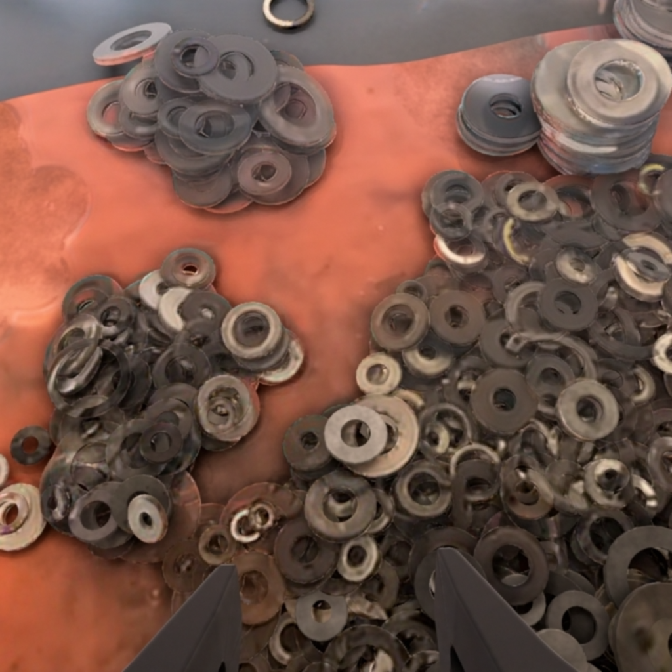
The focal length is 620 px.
[INFO] camera-to-dark metal washer at (484, 546) distance (millimeters): 149
[INFO] distance camera to the spot at (504, 144) (millimeters): 193
[INFO] straight-line distance the spot at (404, 369) to the dark metal washer at (484, 546) (millimeters): 51
[INFO] farther from lens, the spot at (224, 226) or the spot at (413, 541): spot at (224, 226)
[INFO] the spot at (483, 644) z-depth (millimeters): 72
[INFO] the spot at (643, 495) distance from viewpoint (millimeters): 160
[INFO] est. distance the spot at (504, 144) to the spot at (483, 644) (millimeters): 159
[INFO] the spot at (551, 238) camera distance (millimeters): 184
